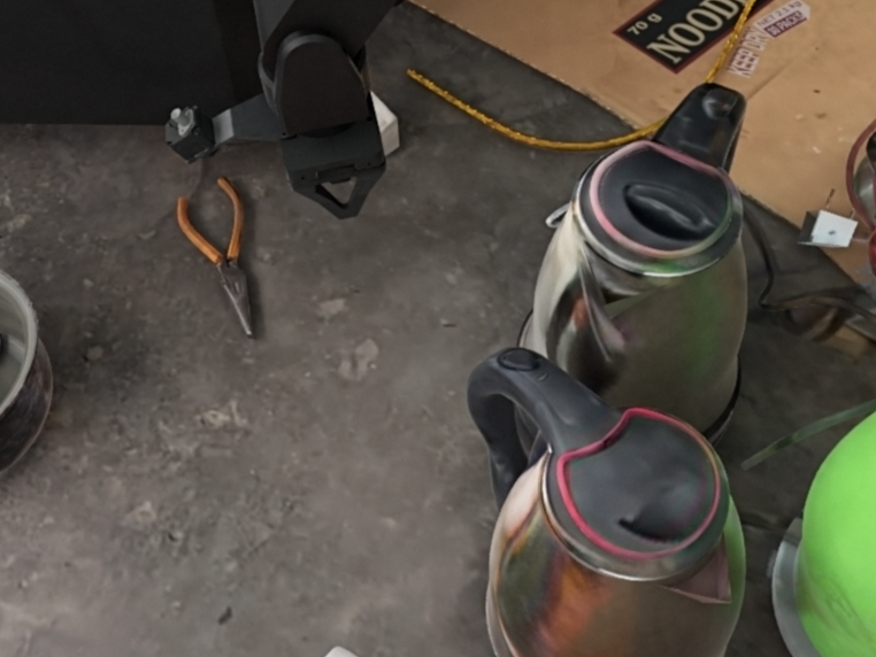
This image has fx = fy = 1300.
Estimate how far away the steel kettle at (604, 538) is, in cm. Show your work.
Actual span ≈ 14.4 cm
Endpoints: (490, 549), (740, 525)
Apparent span = √((740 − 490)² + (549 − 525)²) = 251 px
Depth = focal length × actual span / apparent span = 1300 × 14.4 / 251 = 74.6 cm
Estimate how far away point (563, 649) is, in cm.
72.2
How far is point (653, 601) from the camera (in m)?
0.682
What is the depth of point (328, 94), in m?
0.818
